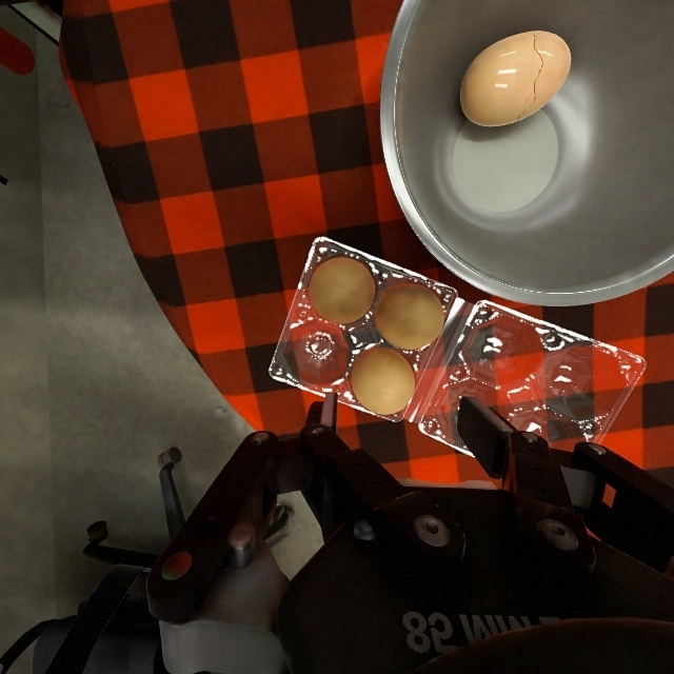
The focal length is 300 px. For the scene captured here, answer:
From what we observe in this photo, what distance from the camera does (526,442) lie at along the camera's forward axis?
111mm

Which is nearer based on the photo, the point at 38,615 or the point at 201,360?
the point at 201,360

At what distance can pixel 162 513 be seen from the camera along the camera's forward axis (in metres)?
1.147

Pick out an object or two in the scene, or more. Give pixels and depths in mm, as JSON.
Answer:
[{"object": "egg", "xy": [391, 387], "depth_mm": 186}]

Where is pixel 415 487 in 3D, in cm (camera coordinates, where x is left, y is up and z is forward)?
(-2.2, -4.3, 8.6)

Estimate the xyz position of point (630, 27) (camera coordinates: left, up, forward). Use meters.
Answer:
(-0.170, 0.179, 0.176)

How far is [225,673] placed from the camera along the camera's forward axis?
5.9 centimetres

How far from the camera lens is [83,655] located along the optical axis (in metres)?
0.492

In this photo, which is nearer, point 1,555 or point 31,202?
point 31,202

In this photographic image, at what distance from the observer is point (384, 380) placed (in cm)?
18.7

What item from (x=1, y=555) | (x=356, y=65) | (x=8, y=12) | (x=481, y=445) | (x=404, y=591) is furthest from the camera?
(x=1, y=555)

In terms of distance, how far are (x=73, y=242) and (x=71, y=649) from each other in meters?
1.013

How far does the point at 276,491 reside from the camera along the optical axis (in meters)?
0.105

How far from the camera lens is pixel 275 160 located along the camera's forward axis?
8.76 inches

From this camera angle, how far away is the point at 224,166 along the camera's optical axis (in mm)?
224

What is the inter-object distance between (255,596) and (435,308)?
0.157 metres

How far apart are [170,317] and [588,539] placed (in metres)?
0.269

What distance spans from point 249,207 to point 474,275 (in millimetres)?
167
